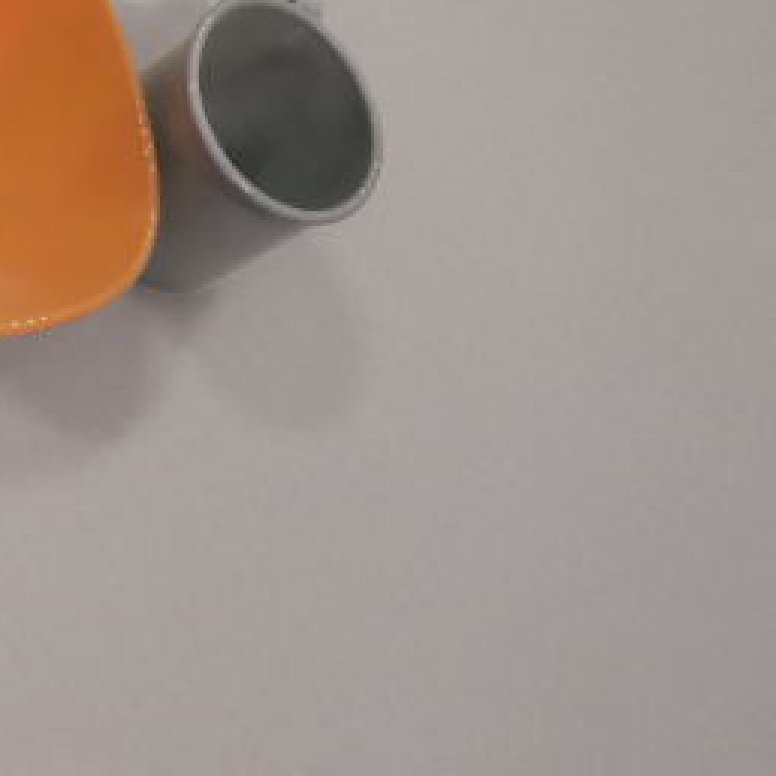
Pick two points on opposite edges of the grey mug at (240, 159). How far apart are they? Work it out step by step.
True span: about 8.2 cm
Opposite edges: (181, 39), (283, 244)
Span in the image = sqrt((283 - 181)^2 + (244 - 39)^2) = 229 px
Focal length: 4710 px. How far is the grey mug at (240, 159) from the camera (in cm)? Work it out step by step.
Distance = focal length * true span / span in the image = 4710 * 8.2 / 229 = 168.7 cm
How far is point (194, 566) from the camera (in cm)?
168.2
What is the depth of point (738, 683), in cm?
181.9
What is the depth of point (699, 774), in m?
1.788
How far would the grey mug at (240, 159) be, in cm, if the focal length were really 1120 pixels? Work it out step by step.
Distance = focal length * true span / span in the image = 1120 * 8.2 / 229 = 40.1 cm
